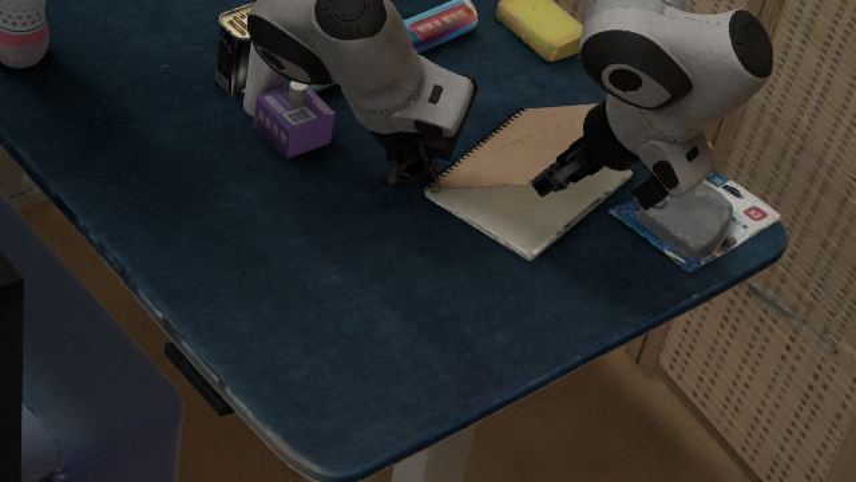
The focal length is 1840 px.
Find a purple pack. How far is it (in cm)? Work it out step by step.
Position in the image: (269, 118)
Endpoints: (258, 131), (330, 107)
Span in pixels = sqrt((330 - 258)^2 + (131 - 107)^2) = 76 px
True span ≈ 8.9 cm
Depth = focal length * true span / span in pixels = 1840 * 8.9 / 76 = 215.5 cm
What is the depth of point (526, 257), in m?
2.046
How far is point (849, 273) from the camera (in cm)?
254.2
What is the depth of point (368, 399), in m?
1.856
